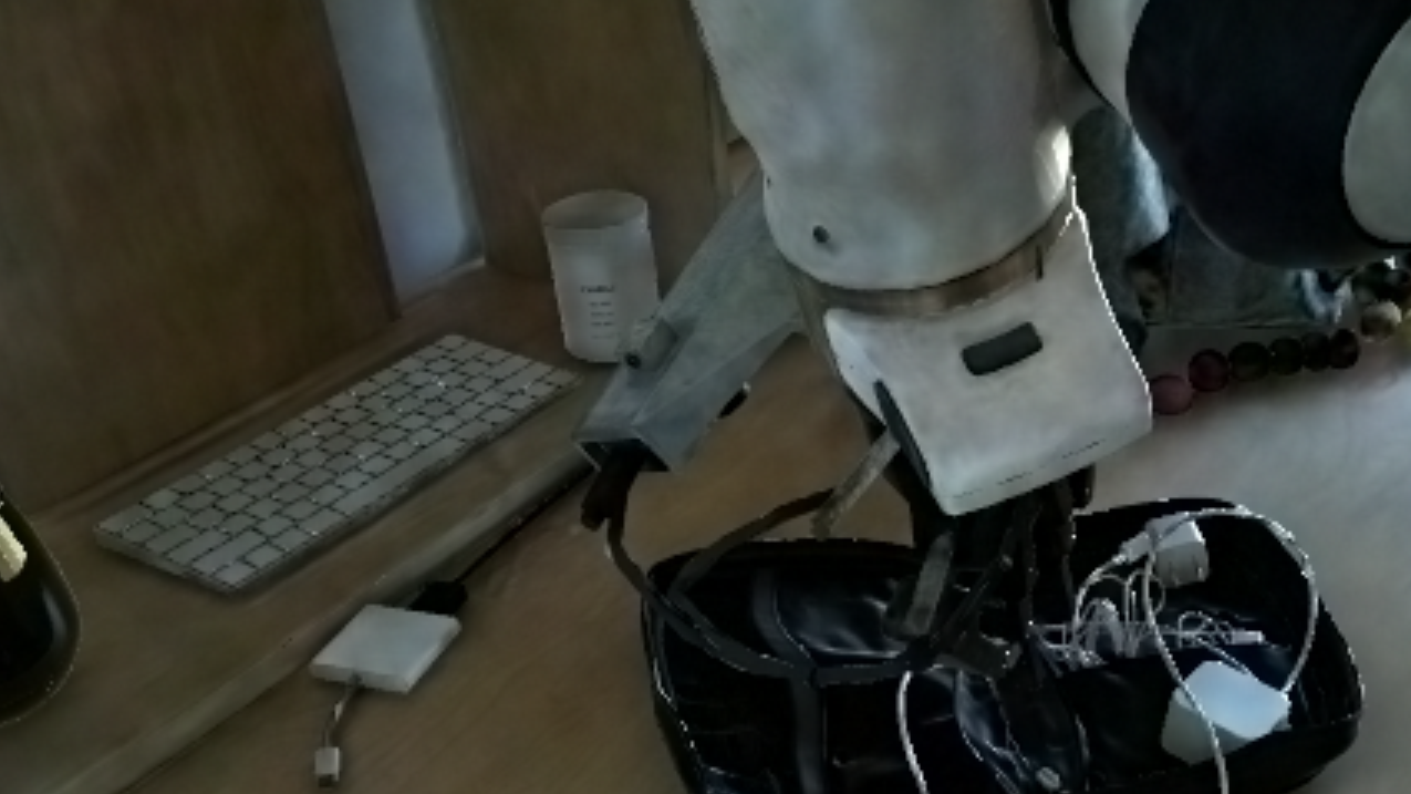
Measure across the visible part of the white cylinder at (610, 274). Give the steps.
Real size ≈ 6.3 cm
Opposite edges: (554, 283), (653, 268)
Apparent size = √((653 − 554)² + (283 − 268)²) = 100 px
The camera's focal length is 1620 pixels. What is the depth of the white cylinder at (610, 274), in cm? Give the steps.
Distance from the camera = focal length × real size / apparent size = 1620 × 6.3 / 100 = 102.1 cm
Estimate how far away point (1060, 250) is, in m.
0.449
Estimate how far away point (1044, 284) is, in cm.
44.5
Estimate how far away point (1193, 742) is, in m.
0.730
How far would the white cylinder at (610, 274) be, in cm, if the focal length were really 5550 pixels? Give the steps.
Distance from the camera = focal length × real size / apparent size = 5550 × 6.3 / 100 = 349.6 cm
